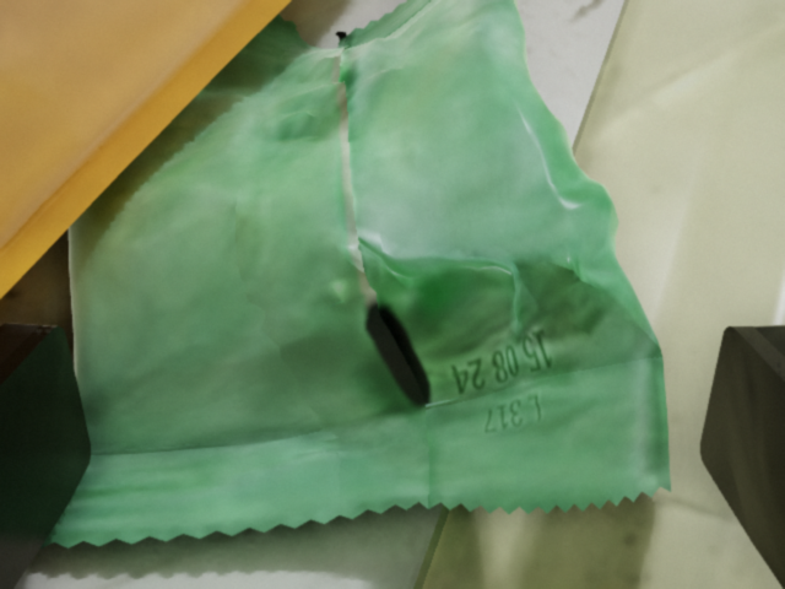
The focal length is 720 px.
**From the tips of the fingers, how far forward along the approach axis is point 685,101, in mm?**
47mm

**How far is point 223,58 laterally from where the fingertips are, in mm?**
left by 24mm

**Euclidean distance, fingertips → point 655,324, in mm?**
47mm

**Determine the axial distance between the fingertips and point 223,58. Give it in mm.**
6mm

**What's the left-right and up-down distance between where the gripper is pointing and point 685,101, in mm?**
right by 56mm, up by 28mm

